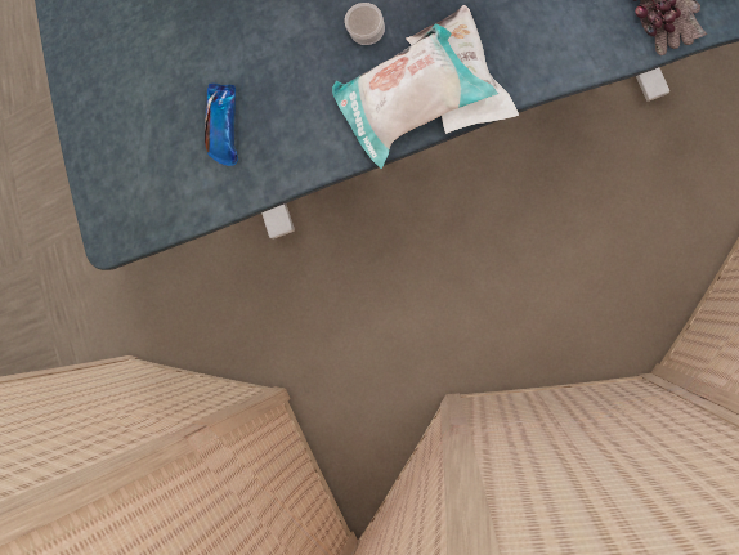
In the comparison between the blue package at pixel (224,135) and the surface at (304,233), the closer to the camera is the blue package at pixel (224,135).
Between the surface at (435,66) and the surface at (415,350), the greater distance from the camera belongs to the surface at (415,350).
The distance between the lens and the surface at (286,462) is 1.59 m.
Measured from the camera, the surface at (528,294) is 1.73 m away.
The distance from the camera to the surface at (411,433) is 1.77 m.
